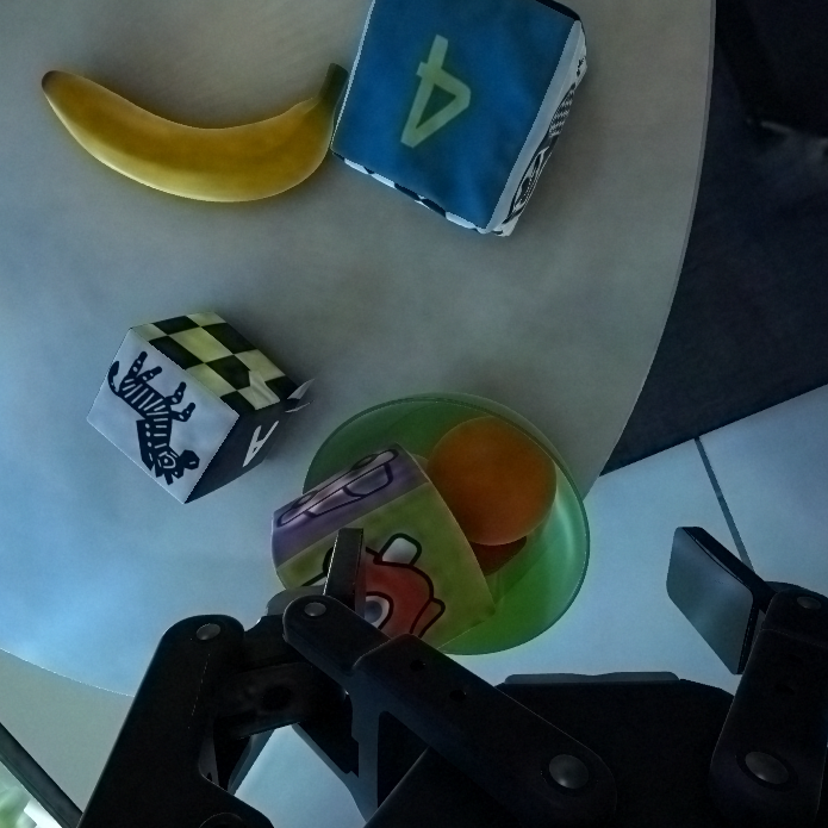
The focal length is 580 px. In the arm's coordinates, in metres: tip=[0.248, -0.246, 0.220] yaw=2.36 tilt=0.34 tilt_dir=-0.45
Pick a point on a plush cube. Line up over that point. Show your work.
Plush cube: pixel (433, 33)
Where the gripper would land: (555, 375)
Error right in the picture ≈ -0.054 m
Error up in the picture ≈ 0.148 m
Picture right, in the arm's axes = (cos(yaw), sin(yaw)) = (cos(2.36), sin(2.36)) = (-0.710, 0.704)
Picture up, in the arm's axes = (-sin(yaw), cos(yaw)) = (-0.704, -0.710)
Move = error right · picture right + error up · picture up = -0.054 · (-0.710, 0.704) + 0.148 · (-0.704, -0.710) = (-0.066, -0.143) m
Goal = tip + move = (0.248, -0.246) + (-0.066, -0.143) = (0.182, -0.389) m
Distance to move = √((-0.066)² + (-0.143)²) = 0.157 m
Lined up already (within 0.02 m)? 0.157 ≥ 0.02, so no
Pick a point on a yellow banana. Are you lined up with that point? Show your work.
Yellow banana: pixel (249, 159)
Where the gripper would land: (555, 375)
Error right in the picture ≈ -0.163 m
Error up in the picture ≈ 0.109 m
Picture right, in the arm's axes = (cos(yaw), sin(yaw)) = (cos(2.36), sin(2.36)) = (-0.710, 0.704)
Picture up, in the arm's axes = (-sin(yaw), cos(yaw)) = (-0.704, -0.710)
Move = error right · picture right + error up · picture up = -0.163 · (-0.710, 0.704) + 0.109 · (-0.704, -0.710) = (0.039, -0.192) m
Goal = tip + move = (0.248, -0.246) + (0.039, -0.192) = (0.287, -0.438) m
Distance to move = √(0.039² + (-0.192)²) = 0.196 m
Lined up (within 0.02 m)? 0.196 ≥ 0.02, so no
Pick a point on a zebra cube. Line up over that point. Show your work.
Zebra cube: pixel (186, 391)
Where the gripper would land: (555, 375)
Error right in the picture ≈ -0.190 m
Error up in the picture ≈ -0.006 m
Picture right, in the arm's axes = (cos(yaw), sin(yaw)) = (cos(2.36), sin(2.36)) = (-0.710, 0.704)
Picture up, in the arm's axes = (-sin(yaw), cos(yaw)) = (-0.704, -0.710)
Move = error right · picture right + error up · picture up = -0.190 · (-0.710, 0.704) + (-0.006) · (-0.704, -0.710) = (0.139, -0.130) m
Goal = tip + move = (0.248, -0.246) + (0.139, -0.130) = (0.387, -0.376) m
Distance to move = √(0.139² + (-0.130)²) = 0.190 m
Lined up already (within 0.02 m)? 0.190 ≥ 0.02, so no
